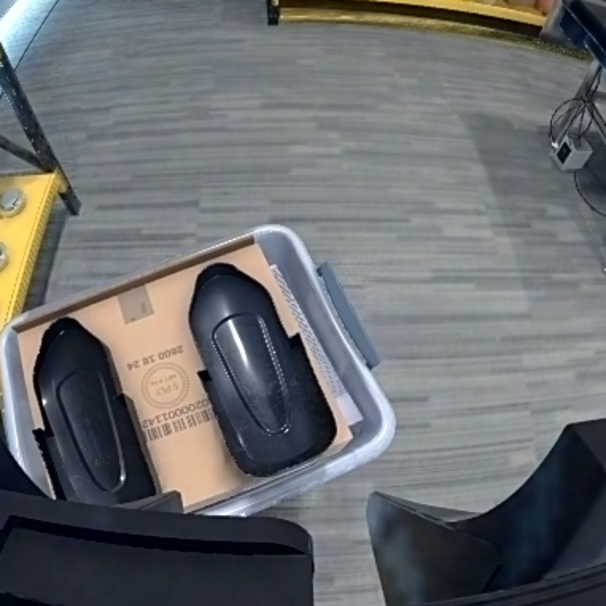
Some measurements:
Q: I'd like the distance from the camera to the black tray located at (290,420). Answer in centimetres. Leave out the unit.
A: 60.8
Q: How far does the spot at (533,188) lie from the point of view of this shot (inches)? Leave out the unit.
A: 63.5
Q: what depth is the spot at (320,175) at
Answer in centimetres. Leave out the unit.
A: 156.2
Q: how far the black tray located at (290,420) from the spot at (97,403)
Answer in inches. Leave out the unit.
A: 10.5
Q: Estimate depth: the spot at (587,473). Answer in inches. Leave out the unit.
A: 1.9
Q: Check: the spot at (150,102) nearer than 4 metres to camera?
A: Yes
